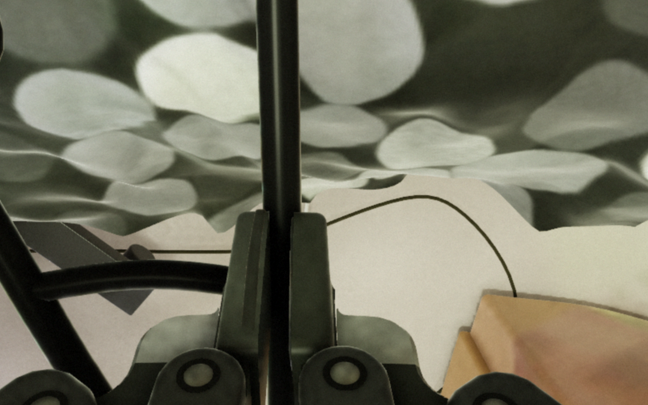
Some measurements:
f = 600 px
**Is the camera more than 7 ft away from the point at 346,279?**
Nope

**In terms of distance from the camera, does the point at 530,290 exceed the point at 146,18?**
Yep

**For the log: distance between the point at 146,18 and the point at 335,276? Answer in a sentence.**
As the crow flies, the point at 146,18 to the point at 335,276 is 3.2 ft.

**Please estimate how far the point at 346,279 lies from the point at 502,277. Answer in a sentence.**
Taking depth into account, the point at 346,279 and the point at 502,277 are 1.1 ft apart.

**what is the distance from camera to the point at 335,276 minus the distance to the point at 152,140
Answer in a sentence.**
Along the optical axis, the point at 335,276 lies beyond the point at 152,140 by 2.7 ft.

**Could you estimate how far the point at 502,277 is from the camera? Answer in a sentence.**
The photo places the point at 502,277 at a depth of 4.2 ft.

